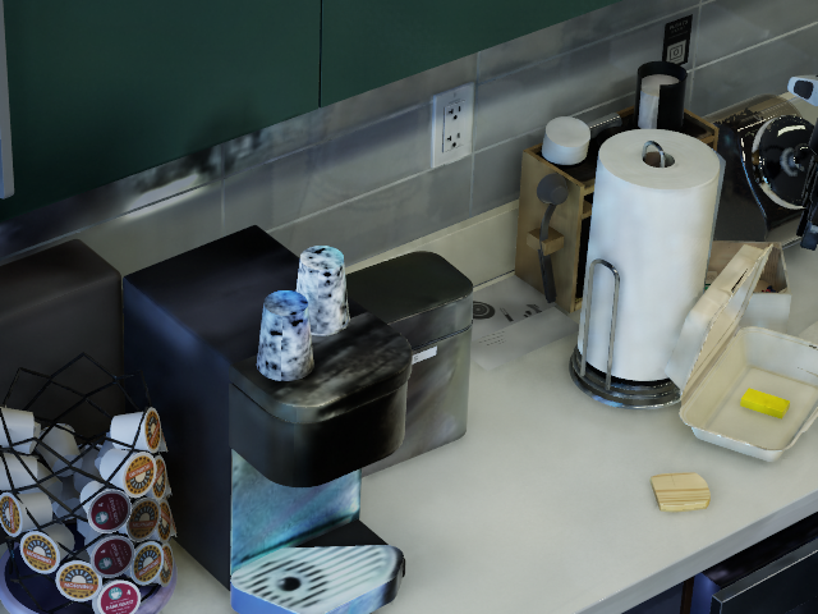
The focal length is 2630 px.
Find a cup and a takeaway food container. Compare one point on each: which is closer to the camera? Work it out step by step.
Cup: pixel (327, 275), depth ≈ 287.6 cm
Takeaway food container: pixel (741, 357), depth ≈ 344.5 cm
Depths: 287.6 < 344.5
Answer: cup
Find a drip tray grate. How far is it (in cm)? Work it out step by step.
Position in the image: (362, 572)
Edge pixels: (231, 583), (394, 577)
Apparent size = √((394 − 231)² + (583 − 577)²) = 163 px
Real size ≈ 18.7 cm
Depth = focal length × real size / apparent size = 2630 × 18.7 / 163 = 301.7 cm
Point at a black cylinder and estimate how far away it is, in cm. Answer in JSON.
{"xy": [674, 122], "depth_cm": 353.7}
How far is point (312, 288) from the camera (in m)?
2.884
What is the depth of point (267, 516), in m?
3.010
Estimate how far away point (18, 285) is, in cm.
297.9
